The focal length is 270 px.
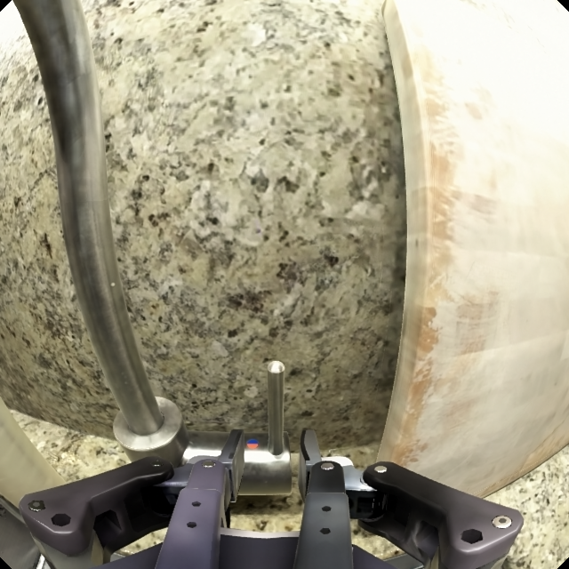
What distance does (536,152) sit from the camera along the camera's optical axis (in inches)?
3.70

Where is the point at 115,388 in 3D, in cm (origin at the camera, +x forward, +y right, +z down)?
(11.6, -8.9, 5.4)

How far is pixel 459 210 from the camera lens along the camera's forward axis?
0.098 metres

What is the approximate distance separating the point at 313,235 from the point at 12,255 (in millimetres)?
243

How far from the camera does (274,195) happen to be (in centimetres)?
14.7

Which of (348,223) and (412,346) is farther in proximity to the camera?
(348,223)

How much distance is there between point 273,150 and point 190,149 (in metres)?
0.047

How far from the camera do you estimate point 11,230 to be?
136 mm

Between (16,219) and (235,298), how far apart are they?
191mm

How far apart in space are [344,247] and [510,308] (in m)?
0.104

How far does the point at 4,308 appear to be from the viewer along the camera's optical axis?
0.159 m

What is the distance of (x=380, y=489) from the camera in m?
0.067

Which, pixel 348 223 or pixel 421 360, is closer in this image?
pixel 421 360

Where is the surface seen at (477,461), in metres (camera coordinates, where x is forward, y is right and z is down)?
(0.131, 0.140, 0.128)

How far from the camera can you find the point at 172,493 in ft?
0.226

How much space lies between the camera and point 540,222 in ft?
0.333

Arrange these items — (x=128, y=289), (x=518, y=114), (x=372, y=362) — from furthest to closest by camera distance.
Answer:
(x=372, y=362) → (x=128, y=289) → (x=518, y=114)
